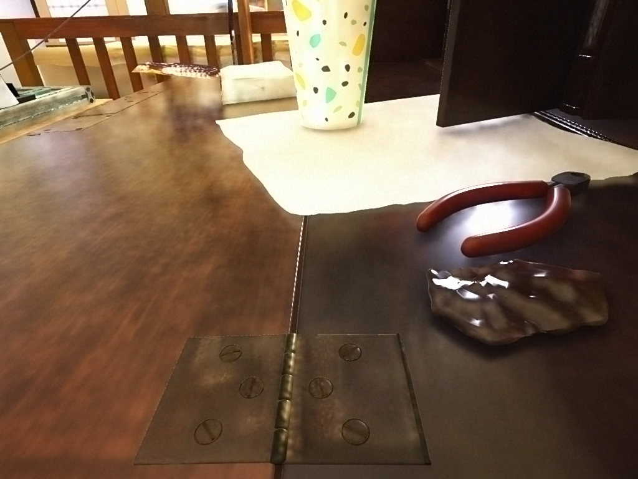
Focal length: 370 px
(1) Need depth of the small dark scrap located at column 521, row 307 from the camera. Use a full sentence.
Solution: The camera is separated from the small dark scrap located at column 521, row 307 by 126 mm.
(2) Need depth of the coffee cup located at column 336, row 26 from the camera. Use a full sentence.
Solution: The camera is separated from the coffee cup located at column 336, row 26 by 293 mm.
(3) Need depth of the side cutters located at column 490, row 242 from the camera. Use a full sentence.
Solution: The camera is separated from the side cutters located at column 490, row 242 by 154 mm.
